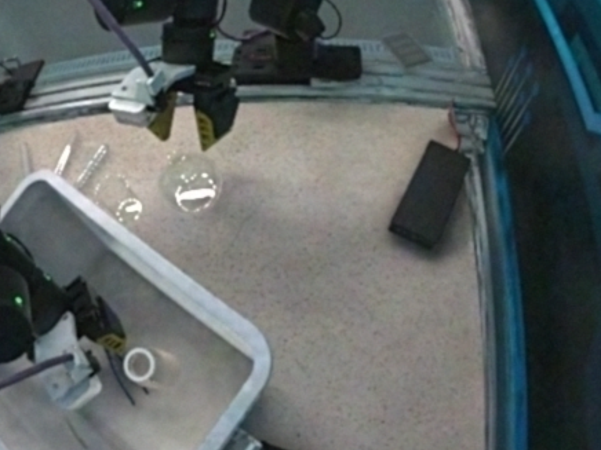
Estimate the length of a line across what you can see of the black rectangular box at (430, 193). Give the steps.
Actual span ≈ 6.3 cm
Edge pixels: (408, 183), (453, 204)
Span in pixels = √((453 − 408)² + (204 − 183)²) = 50 px
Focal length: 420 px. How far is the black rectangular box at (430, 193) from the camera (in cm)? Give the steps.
Depth = focal length × actual span ÷ span in pixels = 420 × 6.3 ÷ 50 = 52.9 cm
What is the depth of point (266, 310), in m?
0.485
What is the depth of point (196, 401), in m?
0.451
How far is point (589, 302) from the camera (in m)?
0.344
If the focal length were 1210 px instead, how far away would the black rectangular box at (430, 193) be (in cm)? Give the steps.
Depth = focal length × actual span ÷ span in pixels = 1210 × 6.3 ÷ 50 = 152.5 cm
